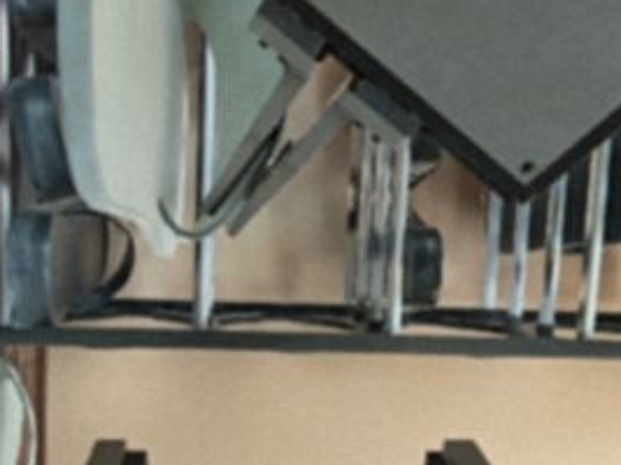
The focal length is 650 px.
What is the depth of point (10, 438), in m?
0.58
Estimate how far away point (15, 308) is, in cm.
45.4
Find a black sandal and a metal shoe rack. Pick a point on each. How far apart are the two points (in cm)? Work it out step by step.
Black sandal: pixel (419, 266), depth ≈ 46.1 cm
Metal shoe rack: pixel (370, 322), depth ≈ 53.6 cm
Difference in the image plane ≈ 4.4 cm
Depth difference = 53.6 - 46.1 = 7.5 cm
Distance = sqrt(difference in the image plane^2 + depth difference^2) = sqrt(4.4^2 + 7.5^2) = 8.7 cm
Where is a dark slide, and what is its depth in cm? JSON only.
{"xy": [47, 249], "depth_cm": 44.9}
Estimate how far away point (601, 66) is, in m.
0.19
